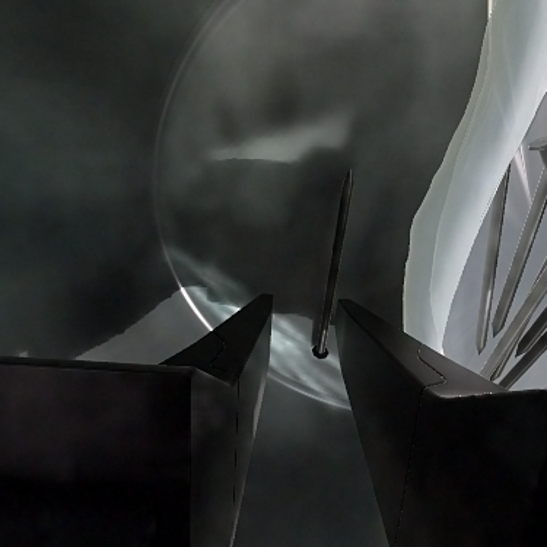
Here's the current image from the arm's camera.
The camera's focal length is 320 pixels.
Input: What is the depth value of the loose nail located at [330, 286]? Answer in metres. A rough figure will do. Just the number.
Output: 0.11
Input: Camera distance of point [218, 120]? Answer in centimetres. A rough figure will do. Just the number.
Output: 9
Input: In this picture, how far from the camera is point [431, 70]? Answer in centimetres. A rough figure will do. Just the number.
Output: 7
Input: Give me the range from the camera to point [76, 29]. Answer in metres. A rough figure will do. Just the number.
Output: 0.06
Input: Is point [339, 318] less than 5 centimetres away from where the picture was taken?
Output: No.
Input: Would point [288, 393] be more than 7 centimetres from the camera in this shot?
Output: Yes.
